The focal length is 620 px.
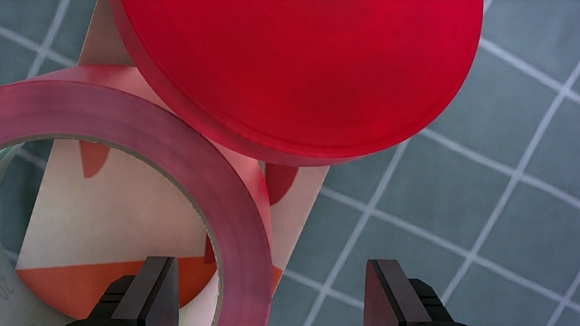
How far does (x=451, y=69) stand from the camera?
15.8 centimetres

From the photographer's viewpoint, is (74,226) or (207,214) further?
(74,226)

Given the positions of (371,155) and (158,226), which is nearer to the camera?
(158,226)

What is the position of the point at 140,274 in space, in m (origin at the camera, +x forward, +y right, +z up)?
(0.138, -0.033, -0.025)

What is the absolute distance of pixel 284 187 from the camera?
0.656ft

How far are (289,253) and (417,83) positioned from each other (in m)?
0.078

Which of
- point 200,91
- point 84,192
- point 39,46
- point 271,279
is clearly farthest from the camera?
point 39,46

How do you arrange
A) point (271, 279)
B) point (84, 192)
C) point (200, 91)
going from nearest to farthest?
point (200, 91) → point (271, 279) → point (84, 192)

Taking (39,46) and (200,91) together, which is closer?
(200,91)

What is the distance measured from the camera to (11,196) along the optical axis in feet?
0.801

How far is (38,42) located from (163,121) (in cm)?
11.1

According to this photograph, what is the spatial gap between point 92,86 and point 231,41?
0.035 m

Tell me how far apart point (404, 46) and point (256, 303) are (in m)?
0.075

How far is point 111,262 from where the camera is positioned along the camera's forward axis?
0.204 metres

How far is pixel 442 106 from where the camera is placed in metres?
0.155

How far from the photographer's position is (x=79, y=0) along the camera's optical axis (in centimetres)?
22.8

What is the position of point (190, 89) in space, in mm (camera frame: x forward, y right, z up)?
(133, -21, 16)

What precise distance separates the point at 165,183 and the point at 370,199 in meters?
0.090

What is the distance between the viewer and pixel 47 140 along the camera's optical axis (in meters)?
0.240

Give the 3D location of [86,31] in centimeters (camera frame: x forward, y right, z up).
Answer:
(23.1, -7.5, 4.9)

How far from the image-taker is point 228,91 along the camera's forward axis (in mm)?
136

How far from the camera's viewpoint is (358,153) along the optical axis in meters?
0.145

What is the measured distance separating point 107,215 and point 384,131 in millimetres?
99
